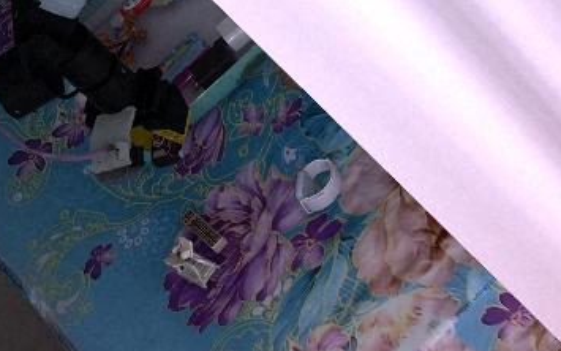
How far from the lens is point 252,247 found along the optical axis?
2621 millimetres

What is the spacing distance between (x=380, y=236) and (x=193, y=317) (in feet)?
0.831

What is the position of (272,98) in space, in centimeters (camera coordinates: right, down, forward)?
(-0.9, -9.0, 273.6)

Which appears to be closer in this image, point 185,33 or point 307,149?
point 307,149

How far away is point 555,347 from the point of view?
7.979ft

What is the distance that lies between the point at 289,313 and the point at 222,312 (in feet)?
0.337

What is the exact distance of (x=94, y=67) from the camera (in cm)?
253.8

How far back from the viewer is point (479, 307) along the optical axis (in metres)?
2.367

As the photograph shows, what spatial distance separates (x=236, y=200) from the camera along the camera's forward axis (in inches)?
105.64

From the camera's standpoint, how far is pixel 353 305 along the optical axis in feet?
8.063

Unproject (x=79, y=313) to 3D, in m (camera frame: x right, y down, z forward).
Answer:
(-0.235, 0.162, 2.718)

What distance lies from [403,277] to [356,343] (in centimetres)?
8.6

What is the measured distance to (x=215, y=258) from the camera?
8.679 ft

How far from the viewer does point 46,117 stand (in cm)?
297.6

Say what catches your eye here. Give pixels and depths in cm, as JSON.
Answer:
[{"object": "patterned rectangular stick", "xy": [209, 237], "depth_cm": 265.0}]

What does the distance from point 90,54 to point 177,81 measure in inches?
12.46

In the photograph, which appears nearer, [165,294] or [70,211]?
[165,294]

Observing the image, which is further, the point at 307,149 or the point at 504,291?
the point at 307,149
